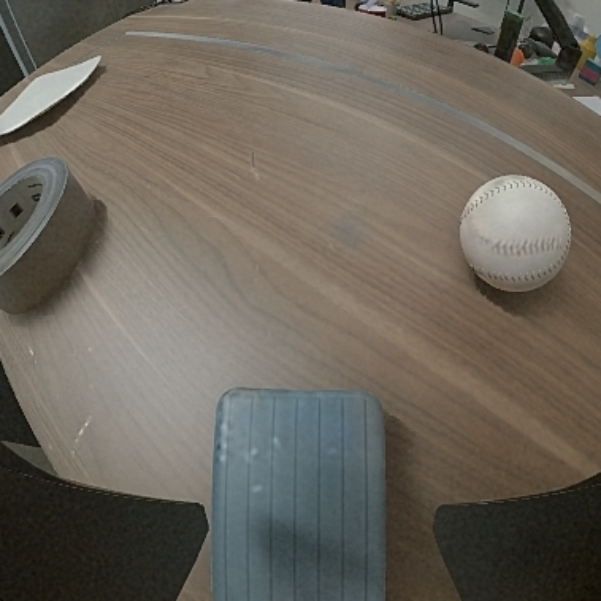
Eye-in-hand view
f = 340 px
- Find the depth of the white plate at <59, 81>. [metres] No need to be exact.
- 0.43 m from the camera.
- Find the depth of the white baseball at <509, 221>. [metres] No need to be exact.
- 0.15 m from the camera.
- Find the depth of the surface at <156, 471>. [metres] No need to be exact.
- 0.17 m from the camera.
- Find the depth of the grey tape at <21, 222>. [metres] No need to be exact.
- 0.25 m from the camera.
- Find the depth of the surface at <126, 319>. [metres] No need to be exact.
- 0.21 m from the camera.
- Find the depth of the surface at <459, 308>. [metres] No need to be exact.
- 0.20 m from the camera.
